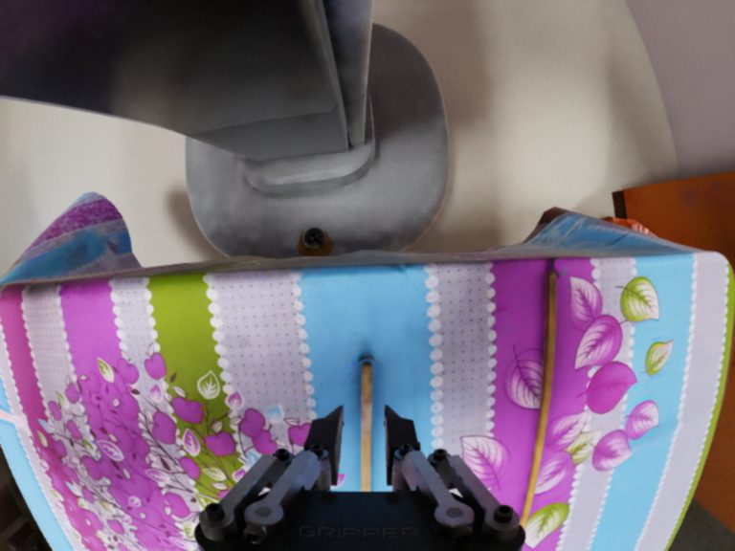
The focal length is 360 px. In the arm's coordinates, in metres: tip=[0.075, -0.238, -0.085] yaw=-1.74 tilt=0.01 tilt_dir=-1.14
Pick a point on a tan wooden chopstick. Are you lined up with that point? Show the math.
Tan wooden chopstick: at (367, 420)
Going straight down, the gripper lands at: (363, 399)
Offset right in the picture: about 0.002 m
Offset up in the picture: about -0.014 m
Picture right, in the arm's axes = (cos(yaw), sin(yaw)) = (cos(-1.74), sin(-1.74)) = (-0.168, -0.986)
Picture up, in the arm's axes = (-sin(yaw), cos(yaw)) = (0.986, -0.168)
Move = offset right * picture right + offset up * picture up = 0.002 * (-0.168, -0.986) + (-0.014) * (0.986, -0.168) = (-0.014, 0.000) m
New position = tip + move = (0.075, -0.238) + (-0.014, 0.000) = (0.061, -0.238) m
Length of the move = sqrt((-0.014)^2 + 0.000^2) = 0.014 m
Lined up (within 0.02 m)? 0.014 < 0.02, so yes
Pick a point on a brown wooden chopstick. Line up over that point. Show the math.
Brown wooden chopstick: at (553, 293)
Going straight down, the gripper lands at: (363, 399)
Offset right in the picture: about 0.116 m
Offset up in the picture: about 0.063 m
Picture right, in the arm's axes = (cos(yaw), sin(yaw)) = (cos(-1.74), sin(-1.74)) = (-0.168, -0.986)
Picture up, in the arm's axes = (-sin(yaw), cos(yaw)) = (0.986, -0.168)
Move = offset right * picture right + offset up * picture up = 0.116 * (-0.168, -0.986) + 0.063 * (0.986, -0.168) = (0.043, -0.125) m
New position = tip + move = (0.075, -0.238) + (0.043, -0.125) = (0.118, -0.363) m
Length of the move = sqrt(0.043^2 + (-0.125)^2) = 0.132 m
Lined up already (within 0.02 m)? 0.132 >= 0.02, so no
